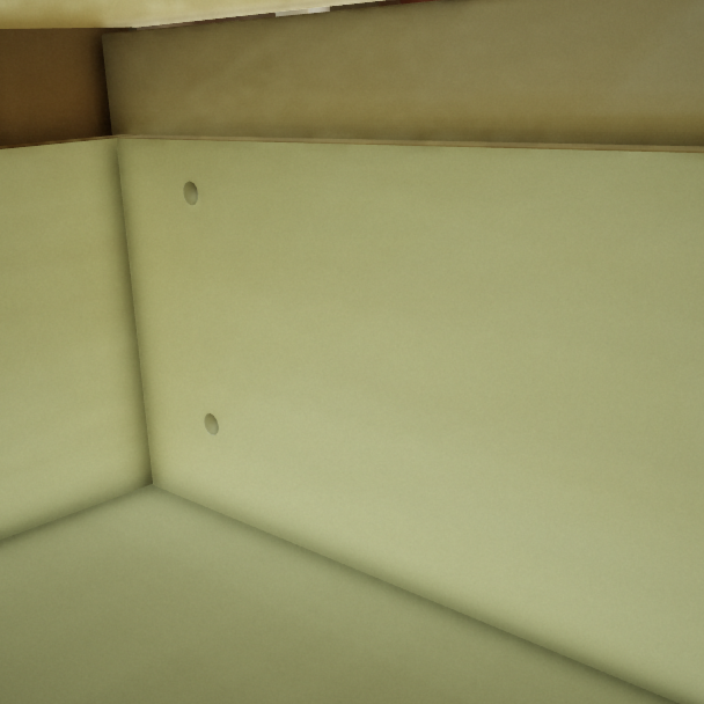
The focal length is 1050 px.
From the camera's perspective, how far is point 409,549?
0.321m

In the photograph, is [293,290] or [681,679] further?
[293,290]

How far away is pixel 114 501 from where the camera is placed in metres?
0.404

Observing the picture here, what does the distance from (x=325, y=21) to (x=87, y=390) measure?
0.166m

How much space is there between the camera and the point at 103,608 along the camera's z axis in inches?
12.75

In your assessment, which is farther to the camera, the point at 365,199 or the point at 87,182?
the point at 87,182

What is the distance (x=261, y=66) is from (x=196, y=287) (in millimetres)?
80

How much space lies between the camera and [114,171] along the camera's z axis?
0.386 m

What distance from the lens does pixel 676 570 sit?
25.4 centimetres

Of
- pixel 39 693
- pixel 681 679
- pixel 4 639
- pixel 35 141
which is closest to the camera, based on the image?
pixel 681 679

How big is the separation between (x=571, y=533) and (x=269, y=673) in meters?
0.090

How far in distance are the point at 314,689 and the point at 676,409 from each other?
119 millimetres

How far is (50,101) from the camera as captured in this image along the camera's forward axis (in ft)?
1.278

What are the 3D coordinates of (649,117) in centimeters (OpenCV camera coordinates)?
(7.0, -5.5, 24.6)

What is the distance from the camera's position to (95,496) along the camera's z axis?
0.402 meters

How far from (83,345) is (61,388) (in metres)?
0.018

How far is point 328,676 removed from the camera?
0.924 ft

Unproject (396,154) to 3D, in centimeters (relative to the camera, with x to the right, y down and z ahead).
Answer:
(1.2, -5.4, 28.9)

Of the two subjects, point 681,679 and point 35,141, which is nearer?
point 681,679

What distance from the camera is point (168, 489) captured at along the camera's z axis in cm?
41.2

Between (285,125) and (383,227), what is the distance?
0.061 meters

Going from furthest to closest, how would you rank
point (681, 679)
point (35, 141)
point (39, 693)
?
point (35, 141), point (39, 693), point (681, 679)

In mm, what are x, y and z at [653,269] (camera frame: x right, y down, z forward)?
(69, -19, 241)
